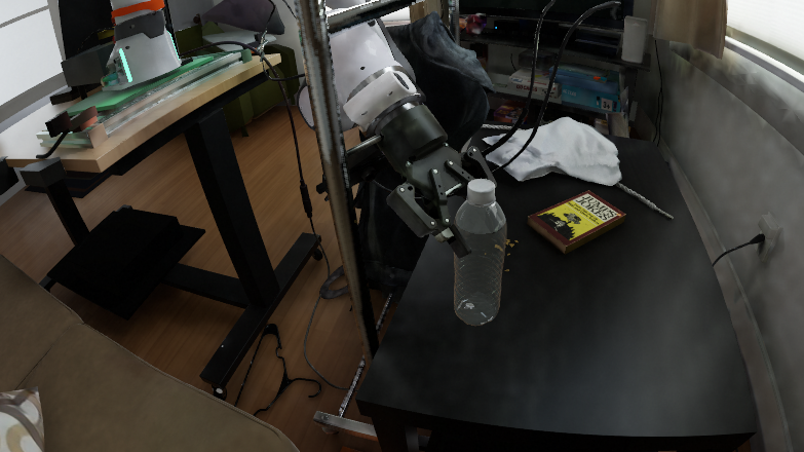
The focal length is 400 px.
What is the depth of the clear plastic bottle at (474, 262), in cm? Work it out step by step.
Actual size: about 5.9 cm
Endpoints: (453, 262), (504, 262)
Size in pixels = 504 - 453 = 51 px
Distance from the camera = focal length * actual size / size in pixels = 400 * 5.9 / 51 = 46.3 cm
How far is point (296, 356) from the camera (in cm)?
105.7
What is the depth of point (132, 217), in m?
1.357
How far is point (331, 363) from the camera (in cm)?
103.5
